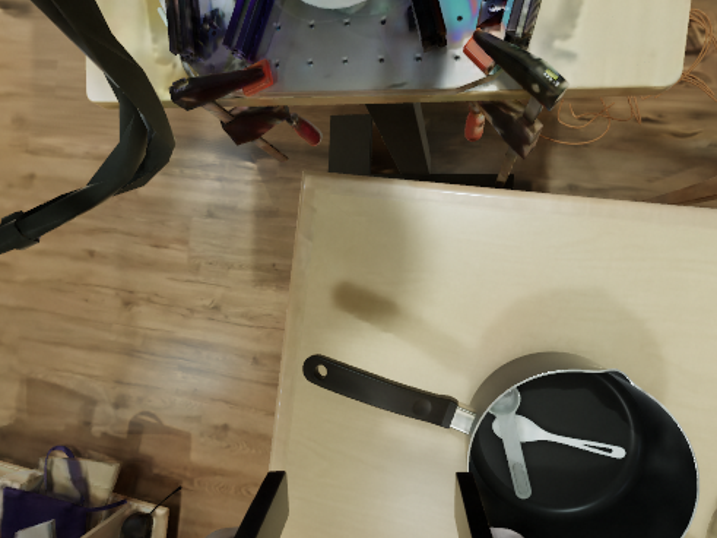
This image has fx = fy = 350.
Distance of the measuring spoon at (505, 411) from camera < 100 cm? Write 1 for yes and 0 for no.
1
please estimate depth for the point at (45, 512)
around 128.4 cm
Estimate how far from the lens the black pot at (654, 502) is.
around 31.9 cm
